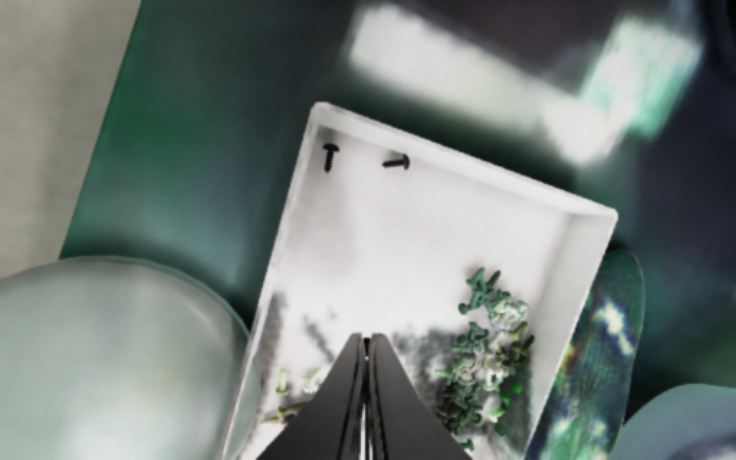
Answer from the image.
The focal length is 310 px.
how far do I still have to push forward to be even with the screws at (459, 396)
Roughly is fine.

2 cm.

the move, not forward, that aims the claw at the screws at (459, 396)? Roughly is fine.

4 cm to the right / 4 cm down.

